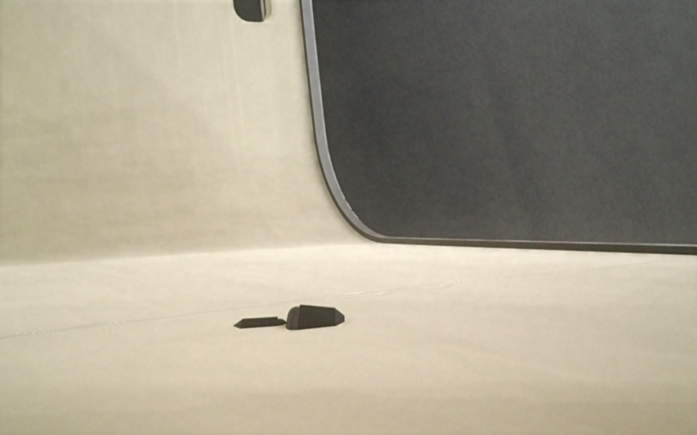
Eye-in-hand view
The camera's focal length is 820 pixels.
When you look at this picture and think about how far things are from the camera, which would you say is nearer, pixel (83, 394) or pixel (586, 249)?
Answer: Pixel (83, 394).
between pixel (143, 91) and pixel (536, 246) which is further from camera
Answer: Pixel (143, 91).
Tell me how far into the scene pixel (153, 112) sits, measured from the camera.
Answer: 27.2 centimetres.
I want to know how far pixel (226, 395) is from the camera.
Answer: 6.3 centimetres.
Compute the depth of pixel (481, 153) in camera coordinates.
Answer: 42.7 centimetres.
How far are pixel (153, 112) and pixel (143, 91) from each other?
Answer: 0.7 centimetres.
